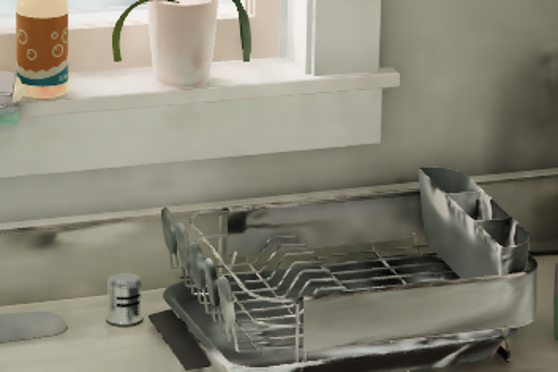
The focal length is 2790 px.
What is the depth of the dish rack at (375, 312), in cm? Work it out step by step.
Physical span ≈ 42.1 cm
Edges: (183, 280), (537, 280)
Span in pixels = 537 - 183 = 354 px
Depth = focal length * physical span / span in pixels = 2790 * 42.1 / 354 = 331.8 cm
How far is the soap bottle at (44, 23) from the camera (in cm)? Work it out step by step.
Physical span ≈ 6.1 cm
Edges: (16, 23), (67, 23)
Span in pixels = 67 - 16 = 51 px
Depth = focal length * physical span / span in pixels = 2790 * 6.1 / 51 = 333.7 cm
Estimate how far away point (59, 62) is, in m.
3.37
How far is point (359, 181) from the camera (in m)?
3.60
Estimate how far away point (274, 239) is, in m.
3.50
